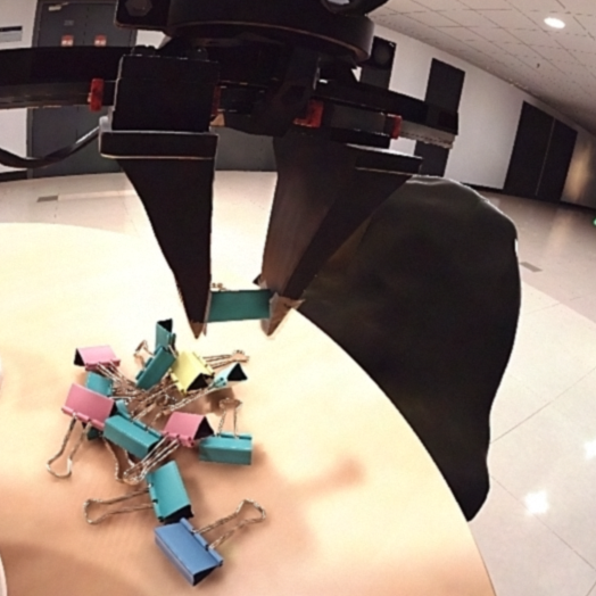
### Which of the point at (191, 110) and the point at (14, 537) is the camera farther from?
the point at (14, 537)

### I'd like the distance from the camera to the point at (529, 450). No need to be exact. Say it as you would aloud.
one hundred twenty-four centimetres

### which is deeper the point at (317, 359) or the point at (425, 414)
the point at (425, 414)

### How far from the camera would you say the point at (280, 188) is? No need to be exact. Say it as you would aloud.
fifteen centimetres

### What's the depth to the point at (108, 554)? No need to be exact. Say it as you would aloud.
thirteen centimetres

